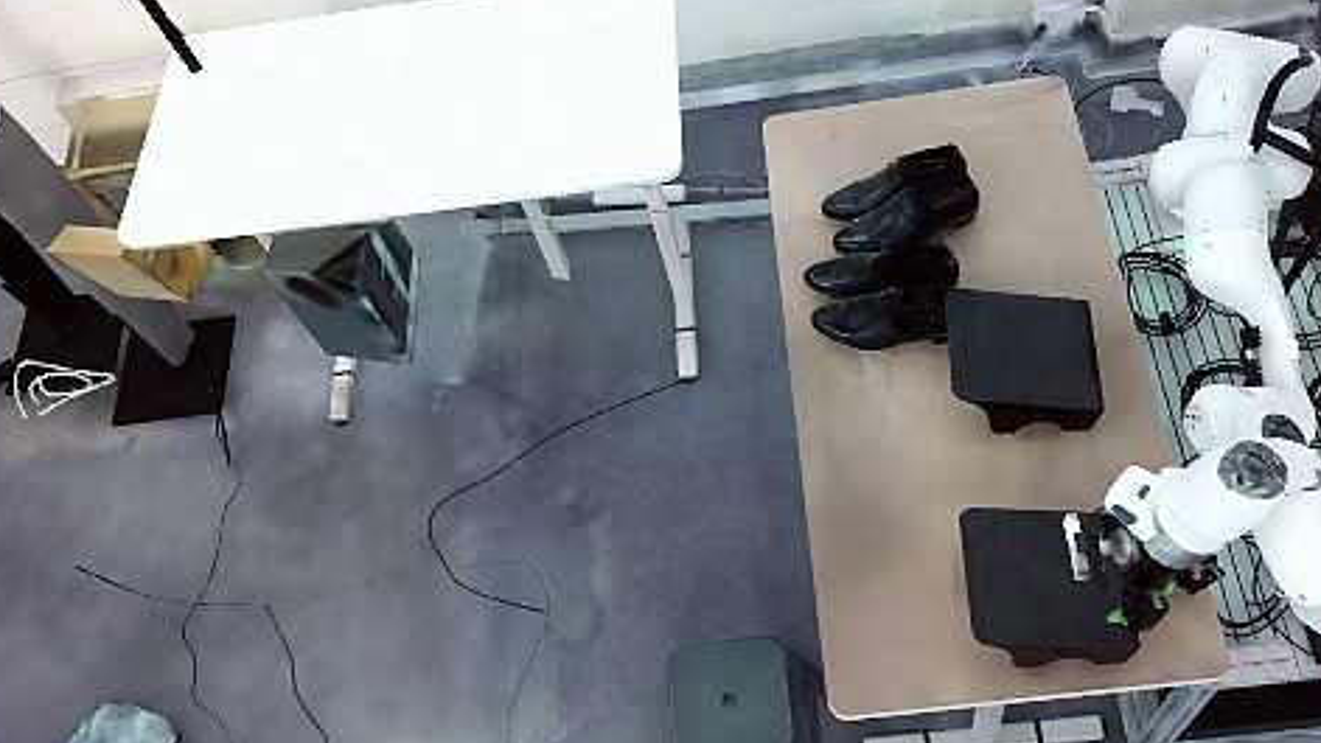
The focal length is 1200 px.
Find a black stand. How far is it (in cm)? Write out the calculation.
Pixel: (1047, 357)
Edge pixels: (950, 362), (1096, 357)
Apparent size = √((1096 − 950)² + (362 − 357)²) = 146 px
True size ≈ 24.9 cm
Distance from the camera = focal length × true size / apparent size = 1200 × 24.9 / 146 = 204.7 cm
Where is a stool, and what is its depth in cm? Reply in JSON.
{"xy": [710, 727], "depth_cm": 227.1}
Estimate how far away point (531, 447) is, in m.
3.13
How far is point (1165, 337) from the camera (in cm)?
220.6
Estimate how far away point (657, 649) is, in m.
2.83
